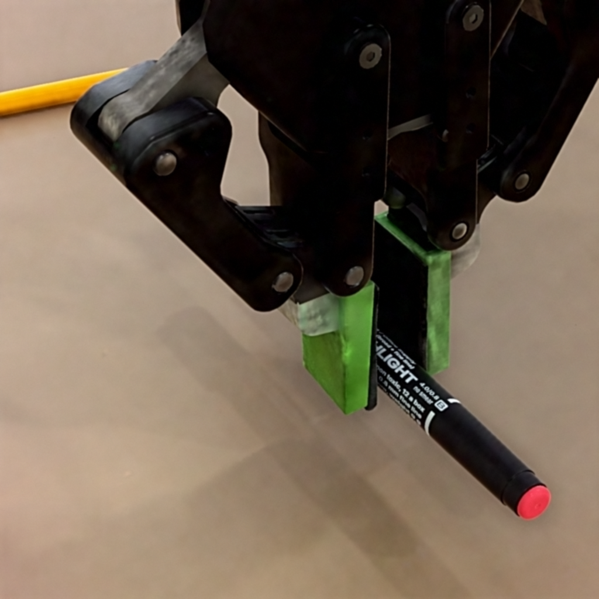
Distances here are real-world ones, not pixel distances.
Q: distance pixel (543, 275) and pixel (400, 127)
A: 124mm
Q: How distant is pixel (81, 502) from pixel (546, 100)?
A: 148mm
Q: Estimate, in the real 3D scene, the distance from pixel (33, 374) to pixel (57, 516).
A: 54mm
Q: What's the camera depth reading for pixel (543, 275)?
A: 440mm
